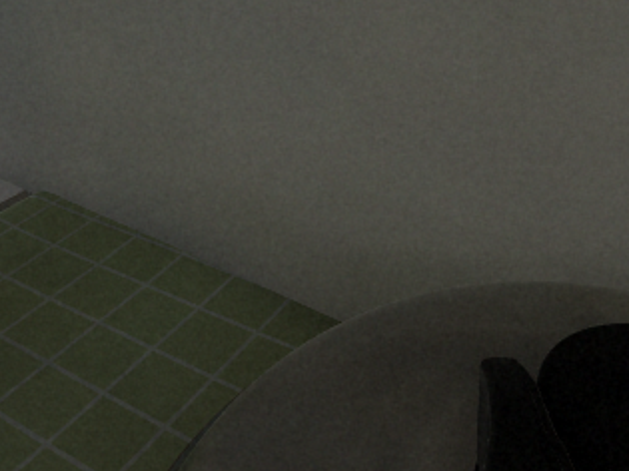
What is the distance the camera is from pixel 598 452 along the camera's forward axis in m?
0.096

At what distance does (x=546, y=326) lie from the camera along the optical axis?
16.9 cm

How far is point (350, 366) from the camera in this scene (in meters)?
0.166

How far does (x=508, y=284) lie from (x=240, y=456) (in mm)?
93

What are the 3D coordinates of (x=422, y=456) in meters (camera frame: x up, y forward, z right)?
(-0.045, 0.135, 0.022)

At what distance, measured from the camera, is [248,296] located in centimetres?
44.4

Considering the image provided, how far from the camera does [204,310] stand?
43.7 centimetres

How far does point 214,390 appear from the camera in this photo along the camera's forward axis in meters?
0.382

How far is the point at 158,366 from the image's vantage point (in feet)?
1.311

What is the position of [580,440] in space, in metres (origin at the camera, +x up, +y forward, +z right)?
(-0.030, 0.098, 0.039)

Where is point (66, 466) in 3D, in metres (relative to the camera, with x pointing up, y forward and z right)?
(-0.118, 0.348, -0.125)

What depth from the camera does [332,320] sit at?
0.421 meters

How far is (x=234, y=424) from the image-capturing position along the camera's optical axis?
0.161 metres

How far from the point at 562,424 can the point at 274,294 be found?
350 mm
